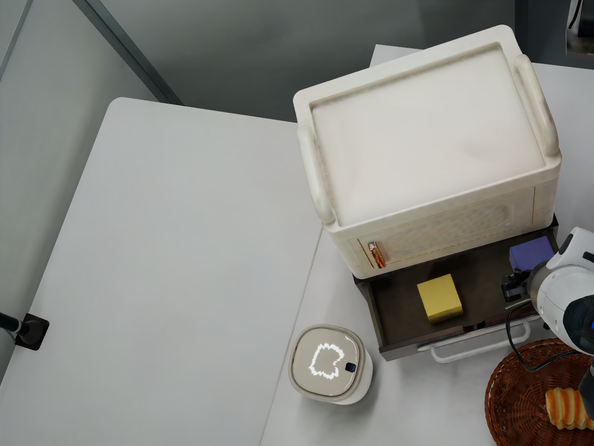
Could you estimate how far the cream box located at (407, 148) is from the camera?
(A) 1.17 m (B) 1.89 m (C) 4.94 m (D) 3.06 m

A

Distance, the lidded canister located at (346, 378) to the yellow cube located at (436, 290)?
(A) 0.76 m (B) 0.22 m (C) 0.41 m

B

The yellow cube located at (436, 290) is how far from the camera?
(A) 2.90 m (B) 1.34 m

B

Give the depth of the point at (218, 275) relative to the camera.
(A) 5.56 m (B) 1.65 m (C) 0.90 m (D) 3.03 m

B

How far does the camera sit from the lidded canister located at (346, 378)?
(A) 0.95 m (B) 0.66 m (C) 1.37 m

C

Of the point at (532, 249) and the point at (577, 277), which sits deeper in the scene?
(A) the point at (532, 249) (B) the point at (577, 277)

A

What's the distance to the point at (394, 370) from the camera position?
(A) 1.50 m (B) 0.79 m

A

